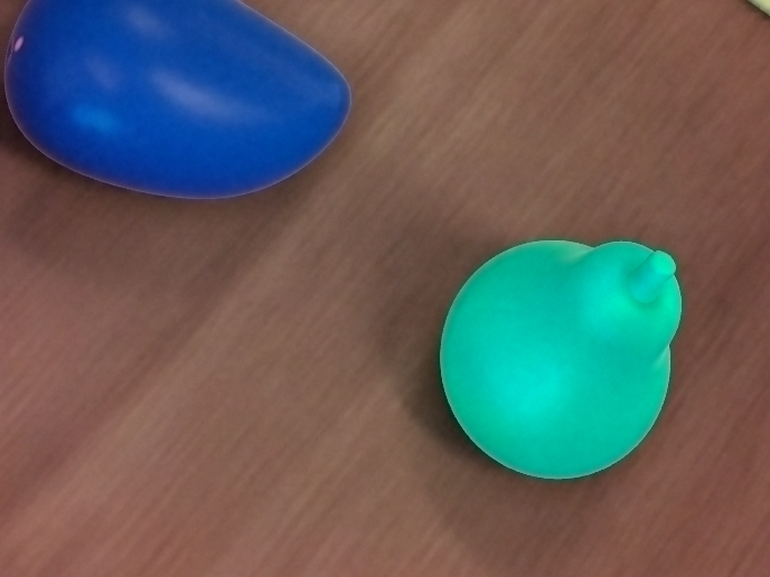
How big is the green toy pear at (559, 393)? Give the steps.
Physical span ≈ 4.1 cm
Edge pixels: (558, 478), (562, 240)
Apparent span = √((562 - 558)² + (478 - 240)²) = 238 px
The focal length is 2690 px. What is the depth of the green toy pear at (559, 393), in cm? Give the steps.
Distance from the camera = focal length · physical span / apparent span = 2690 · 4.1 / 238 = 46.3 cm
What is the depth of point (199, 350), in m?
0.462
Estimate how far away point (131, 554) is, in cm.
44.4
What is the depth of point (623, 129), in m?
0.518
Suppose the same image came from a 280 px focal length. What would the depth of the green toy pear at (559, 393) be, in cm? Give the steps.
Distance from the camera = focal length · physical span / apparent span = 280 · 4.1 / 238 = 4.8 cm
